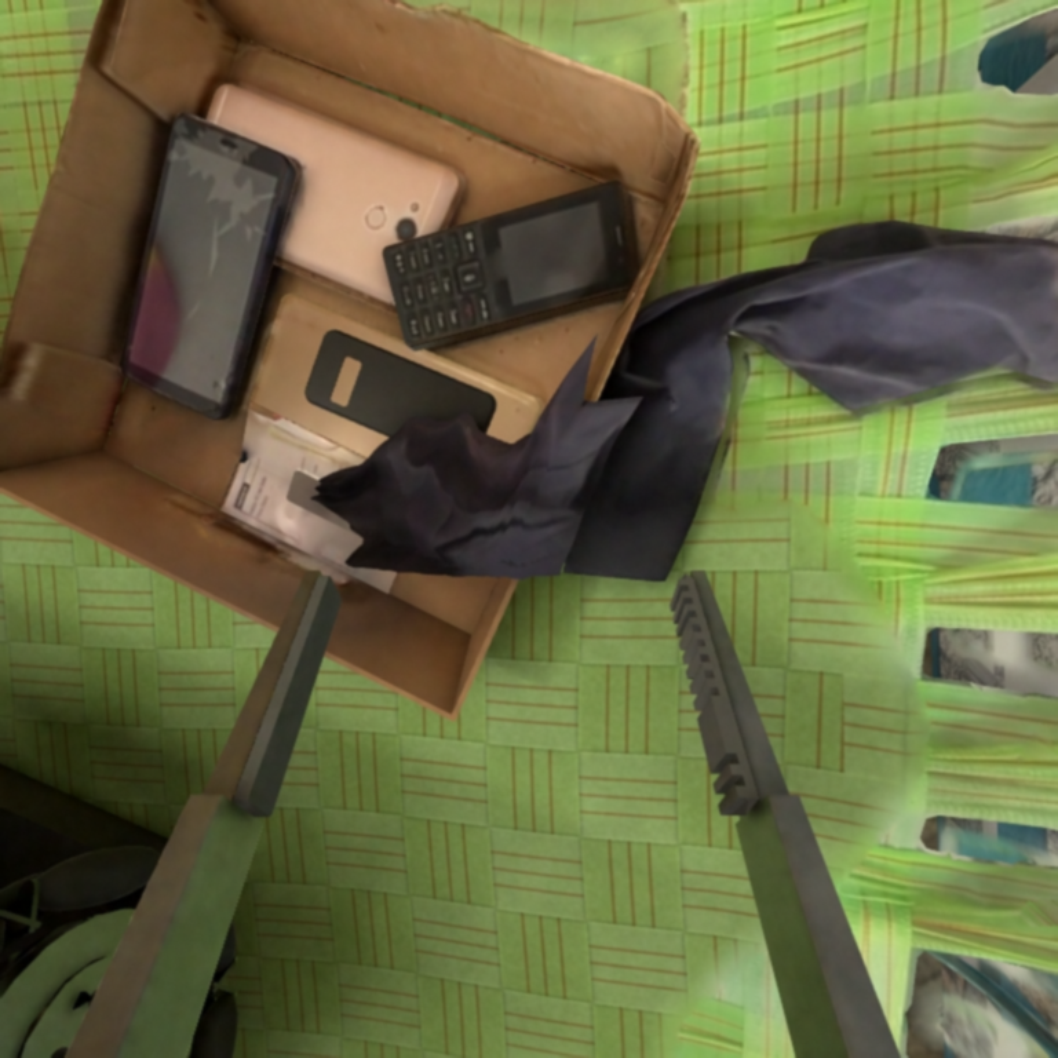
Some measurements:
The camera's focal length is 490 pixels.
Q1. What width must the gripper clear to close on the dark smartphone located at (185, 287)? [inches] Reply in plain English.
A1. Close to 3.0 in.

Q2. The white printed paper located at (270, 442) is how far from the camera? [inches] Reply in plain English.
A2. Roughly 12.0 in from the viewpoint.

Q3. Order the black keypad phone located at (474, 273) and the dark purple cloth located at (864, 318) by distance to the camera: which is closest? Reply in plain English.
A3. Going with the dark purple cloth.

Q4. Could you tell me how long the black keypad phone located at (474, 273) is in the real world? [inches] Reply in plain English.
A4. 5.3 in, roughly.

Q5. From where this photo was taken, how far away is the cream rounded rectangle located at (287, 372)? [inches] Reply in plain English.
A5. Somewhere near 11.8 in.

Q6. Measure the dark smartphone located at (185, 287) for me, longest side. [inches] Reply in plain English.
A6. Around 6.2 in long.

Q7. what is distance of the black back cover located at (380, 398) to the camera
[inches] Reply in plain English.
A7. About 11.5 in.

